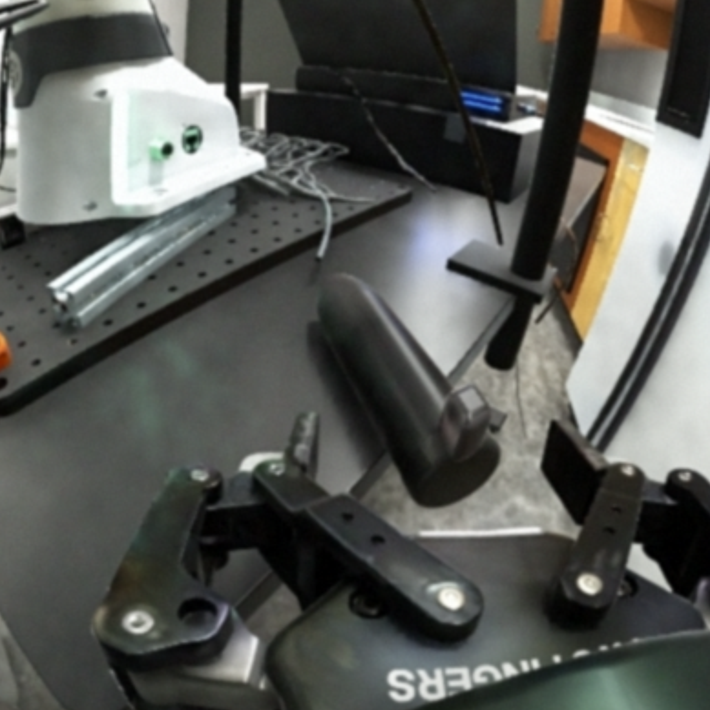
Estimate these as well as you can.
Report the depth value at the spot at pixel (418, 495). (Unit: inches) 6.5 inches.
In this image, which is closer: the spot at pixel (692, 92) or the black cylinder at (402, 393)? The black cylinder at (402, 393).
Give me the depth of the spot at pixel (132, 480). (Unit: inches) 6.9 inches.
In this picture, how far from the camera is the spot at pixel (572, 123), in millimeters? 258 millimeters.
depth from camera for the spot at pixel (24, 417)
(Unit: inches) 7.6 inches.
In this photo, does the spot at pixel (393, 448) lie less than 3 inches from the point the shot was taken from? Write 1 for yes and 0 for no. 0
